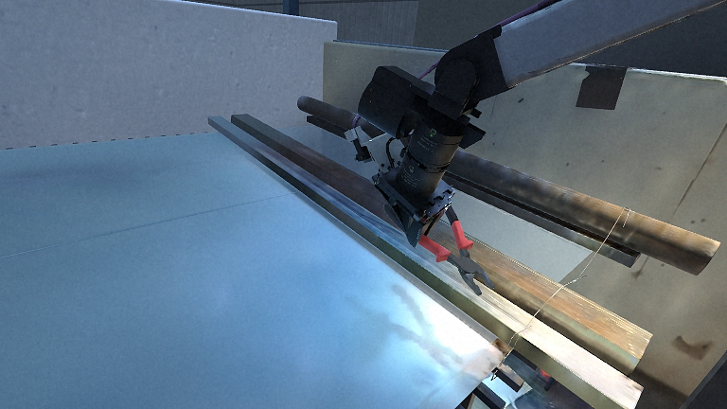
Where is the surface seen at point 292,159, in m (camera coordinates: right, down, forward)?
(-0.230, -0.147, 1.070)

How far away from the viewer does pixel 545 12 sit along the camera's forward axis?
11.16 inches

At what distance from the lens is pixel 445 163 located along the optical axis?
393 millimetres

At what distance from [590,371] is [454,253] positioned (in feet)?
0.905

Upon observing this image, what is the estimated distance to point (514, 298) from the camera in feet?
1.842

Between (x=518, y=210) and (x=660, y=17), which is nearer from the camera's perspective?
(x=660, y=17)

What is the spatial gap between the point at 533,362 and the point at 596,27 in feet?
1.357

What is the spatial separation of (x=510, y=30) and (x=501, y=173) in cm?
65.4

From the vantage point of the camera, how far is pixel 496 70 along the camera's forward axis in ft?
1.010

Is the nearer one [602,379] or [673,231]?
[602,379]

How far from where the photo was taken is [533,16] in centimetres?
28.8

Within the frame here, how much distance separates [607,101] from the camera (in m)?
0.961

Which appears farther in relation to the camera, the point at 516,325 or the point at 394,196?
the point at 516,325

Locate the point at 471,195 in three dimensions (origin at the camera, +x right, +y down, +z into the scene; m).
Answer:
(0.320, -0.027, 0.967)

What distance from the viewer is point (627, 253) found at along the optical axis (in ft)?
2.312

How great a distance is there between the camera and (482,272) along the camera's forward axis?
1.511 ft

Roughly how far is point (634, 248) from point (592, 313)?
0.305 m
